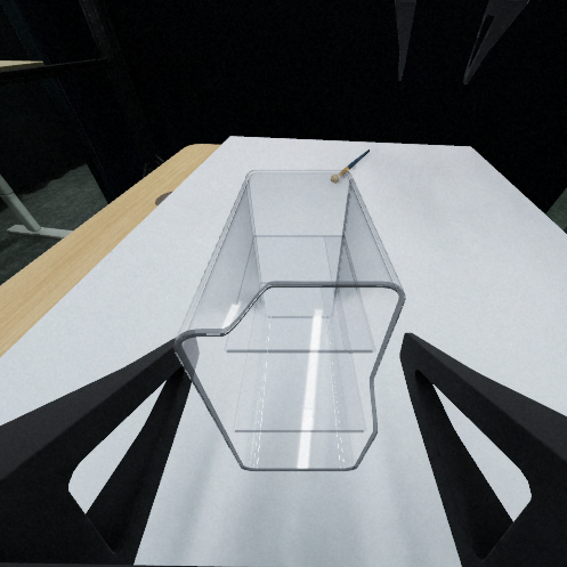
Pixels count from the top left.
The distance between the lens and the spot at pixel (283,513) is 0.14m.
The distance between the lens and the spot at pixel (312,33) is 0.95m.
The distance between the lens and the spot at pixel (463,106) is 1.03m.
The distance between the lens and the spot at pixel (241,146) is 0.50m.
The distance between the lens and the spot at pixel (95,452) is 0.16m.
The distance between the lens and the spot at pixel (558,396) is 0.17m.
